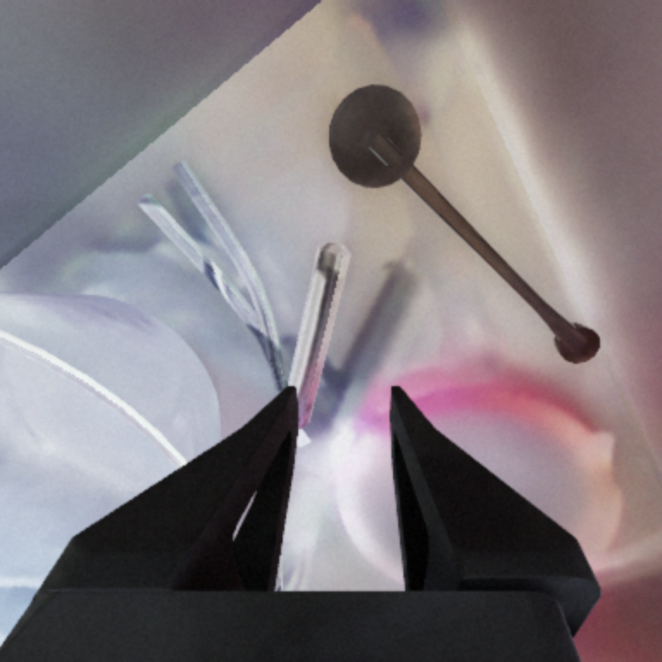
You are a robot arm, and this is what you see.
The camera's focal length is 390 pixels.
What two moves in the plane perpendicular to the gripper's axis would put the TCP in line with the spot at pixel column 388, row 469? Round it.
Aligning the claw with the spot at pixel column 388, row 469 in the gripper frame takes 3 centimeters right and 16 centimeters down.
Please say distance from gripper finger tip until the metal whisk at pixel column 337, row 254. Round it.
About 11 centimeters from the metal whisk at pixel column 337, row 254.
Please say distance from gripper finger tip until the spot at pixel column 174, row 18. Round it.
About 16 centimeters from the spot at pixel column 174, row 18.
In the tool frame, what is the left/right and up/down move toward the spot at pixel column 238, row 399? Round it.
Aligning the claw with the spot at pixel column 238, row 399 in the end effector's frame takes 8 centimeters left and 10 centimeters down.
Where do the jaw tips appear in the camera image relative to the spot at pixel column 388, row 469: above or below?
In the camera image, the jaw tips are above the spot at pixel column 388, row 469.
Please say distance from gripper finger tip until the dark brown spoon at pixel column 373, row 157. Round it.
About 14 centimeters from the dark brown spoon at pixel column 373, row 157.
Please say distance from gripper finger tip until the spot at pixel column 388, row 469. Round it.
About 19 centimeters from the spot at pixel column 388, row 469.
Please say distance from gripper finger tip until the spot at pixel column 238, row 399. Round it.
About 18 centimeters from the spot at pixel column 238, row 399.
